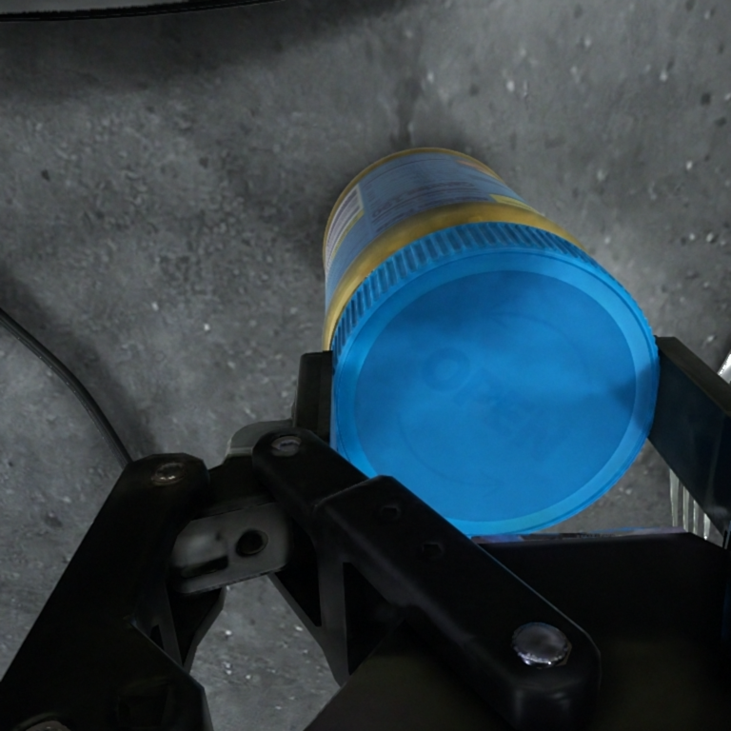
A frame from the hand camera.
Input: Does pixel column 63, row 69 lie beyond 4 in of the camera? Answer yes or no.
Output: yes
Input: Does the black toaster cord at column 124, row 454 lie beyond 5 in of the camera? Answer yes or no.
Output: yes
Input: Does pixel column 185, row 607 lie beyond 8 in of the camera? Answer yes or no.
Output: no
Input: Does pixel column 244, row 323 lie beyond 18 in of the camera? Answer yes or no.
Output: no
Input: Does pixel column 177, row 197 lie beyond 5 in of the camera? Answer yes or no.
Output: yes
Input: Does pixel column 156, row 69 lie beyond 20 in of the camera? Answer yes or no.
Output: no
